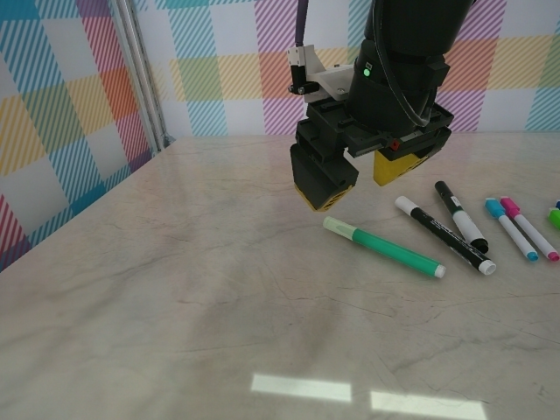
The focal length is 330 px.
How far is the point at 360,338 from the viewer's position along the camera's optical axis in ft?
0.860

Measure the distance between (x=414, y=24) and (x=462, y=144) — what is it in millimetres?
482

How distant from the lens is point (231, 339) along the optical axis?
27.0 cm

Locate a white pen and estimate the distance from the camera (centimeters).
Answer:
[529,250], 32.2 centimeters

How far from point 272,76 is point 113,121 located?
1.072ft

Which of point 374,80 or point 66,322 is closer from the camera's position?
point 374,80

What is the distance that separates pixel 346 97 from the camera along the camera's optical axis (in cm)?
26.2

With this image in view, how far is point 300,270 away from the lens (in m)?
0.335

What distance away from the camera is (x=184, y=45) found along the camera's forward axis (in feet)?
2.186

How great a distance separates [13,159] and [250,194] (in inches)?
12.70

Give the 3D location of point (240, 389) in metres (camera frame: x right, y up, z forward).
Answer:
(-0.028, -0.129, 0.233)

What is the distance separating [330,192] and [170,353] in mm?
182

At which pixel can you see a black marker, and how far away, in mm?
[451,238], 341 mm

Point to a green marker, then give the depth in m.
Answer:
(416, 261), 0.317 m

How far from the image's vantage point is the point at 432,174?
0.500 metres

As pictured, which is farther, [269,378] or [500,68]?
[500,68]

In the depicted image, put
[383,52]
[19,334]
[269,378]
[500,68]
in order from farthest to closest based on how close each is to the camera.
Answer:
1. [500,68]
2. [19,334]
3. [269,378]
4. [383,52]

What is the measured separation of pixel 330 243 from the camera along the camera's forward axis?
1.216ft

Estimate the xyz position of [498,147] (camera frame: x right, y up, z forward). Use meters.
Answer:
(0.382, 0.110, 0.571)

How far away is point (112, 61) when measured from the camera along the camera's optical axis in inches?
24.65
